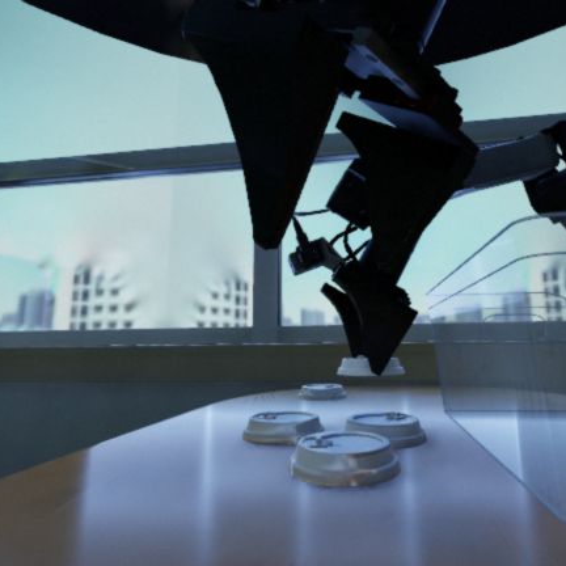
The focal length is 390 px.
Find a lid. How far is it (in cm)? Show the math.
Position in the image: (313, 457)
Edge pixels: (289, 459), (397, 459)
Apparent size = 397 − 289 = 108 px
Actual size ≈ 7.7 cm
Depth = focal length × actual size ÷ apparent size = 390 × 7.7 ÷ 108 = 27.8 cm
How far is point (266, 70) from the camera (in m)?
0.141
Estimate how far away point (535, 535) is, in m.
0.181
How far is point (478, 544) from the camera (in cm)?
17.3
